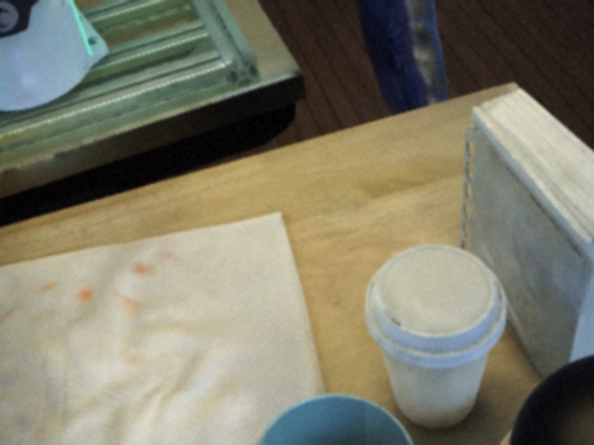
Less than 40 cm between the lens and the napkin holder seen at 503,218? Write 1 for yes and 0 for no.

0

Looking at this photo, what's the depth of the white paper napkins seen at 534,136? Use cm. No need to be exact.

Its depth is about 54 cm.

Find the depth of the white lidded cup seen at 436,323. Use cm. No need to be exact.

It's about 51 cm away.

